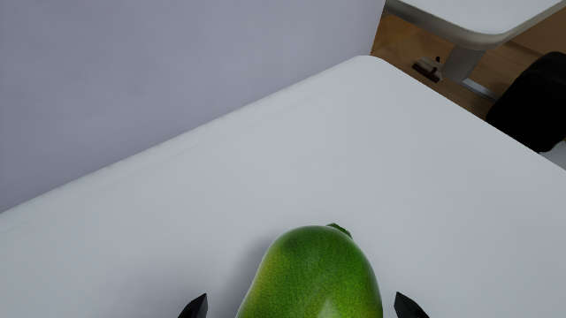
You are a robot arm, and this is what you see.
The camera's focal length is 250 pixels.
nearer of the surface at column 448, row 310 and the surface at column 113, row 85: the surface at column 448, row 310
viewer distance to the surface at column 453, row 269: 166 millimetres
the surface at column 515, row 121 camera range: 1139 millimetres
viewer distance to the surface at column 174, row 317: 150 millimetres
the surface at column 110, row 208 depth: 193 millimetres
depth at the surface at column 281, row 34: 229 millimetres
the surface at column 448, row 310 ↔ the surface at column 515, row 121 distance: 1404 millimetres
